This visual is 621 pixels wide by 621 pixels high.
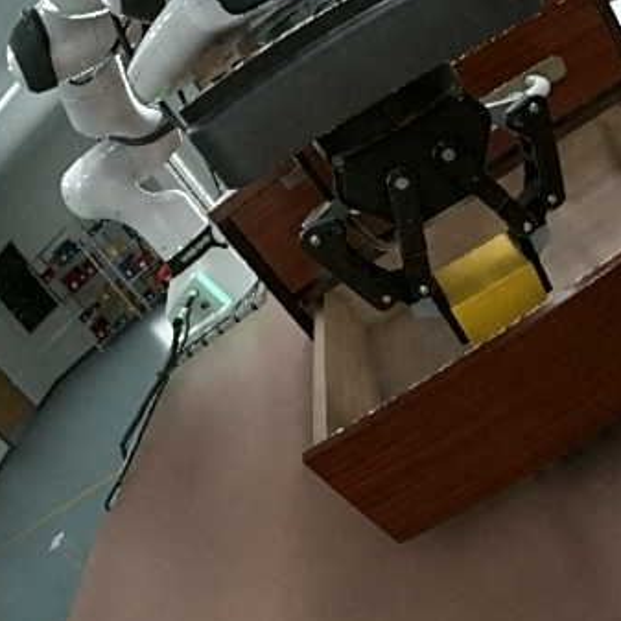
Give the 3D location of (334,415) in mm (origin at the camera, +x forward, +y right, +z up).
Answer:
(277, 13, -60)

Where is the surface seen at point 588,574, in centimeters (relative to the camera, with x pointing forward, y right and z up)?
(18.7, 12.8, -13.0)

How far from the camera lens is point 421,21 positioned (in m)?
0.12

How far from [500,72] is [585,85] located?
7.0 centimetres

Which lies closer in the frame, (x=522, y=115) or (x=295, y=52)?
(x=295, y=52)

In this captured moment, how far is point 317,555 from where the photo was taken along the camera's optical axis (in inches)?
12.66

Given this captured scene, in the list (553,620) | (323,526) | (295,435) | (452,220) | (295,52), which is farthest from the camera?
(295,435)

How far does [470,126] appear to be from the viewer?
8.23 inches

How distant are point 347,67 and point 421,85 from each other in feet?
0.21

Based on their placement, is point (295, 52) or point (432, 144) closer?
point (295, 52)

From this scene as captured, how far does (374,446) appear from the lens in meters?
0.23

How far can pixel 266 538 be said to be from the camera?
37.1 centimetres

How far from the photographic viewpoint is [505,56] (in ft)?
0.97

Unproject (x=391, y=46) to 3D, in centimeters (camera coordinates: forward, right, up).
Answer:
(12.7, 2.1, 7.6)

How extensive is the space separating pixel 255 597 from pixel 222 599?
39 mm

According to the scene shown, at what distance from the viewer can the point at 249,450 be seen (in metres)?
0.50

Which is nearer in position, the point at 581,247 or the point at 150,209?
the point at 581,247

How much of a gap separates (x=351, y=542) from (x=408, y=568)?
0.183ft

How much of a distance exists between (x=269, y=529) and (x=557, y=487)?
0.768ft

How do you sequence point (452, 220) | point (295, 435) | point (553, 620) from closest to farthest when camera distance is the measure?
1. point (553, 620)
2. point (452, 220)
3. point (295, 435)

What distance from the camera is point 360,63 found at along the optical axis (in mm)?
130

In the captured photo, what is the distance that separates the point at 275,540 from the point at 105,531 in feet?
1.12

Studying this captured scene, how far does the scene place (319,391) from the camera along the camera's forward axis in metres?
0.29
